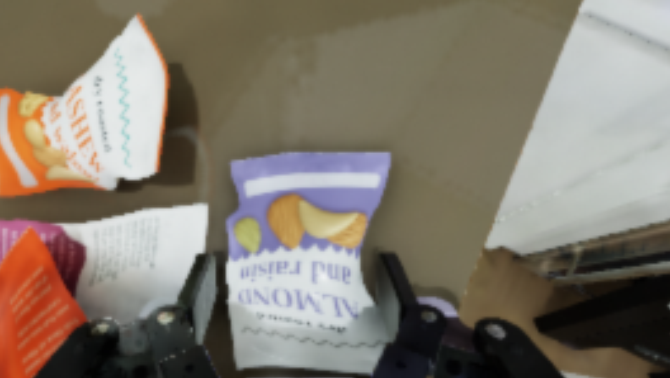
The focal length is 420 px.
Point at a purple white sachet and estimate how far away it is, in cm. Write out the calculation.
Location: (310, 206)
Edge pixels: (308, 152), (308, 367)
Size in pixels = 367 - 152 = 215 px
Real size ≈ 9.3 cm
Distance = focal length · real size / size in pixels = 420 · 9.3 / 215 = 18.2 cm
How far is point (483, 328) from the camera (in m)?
0.125
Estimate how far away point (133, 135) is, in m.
0.166
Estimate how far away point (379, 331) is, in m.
0.166
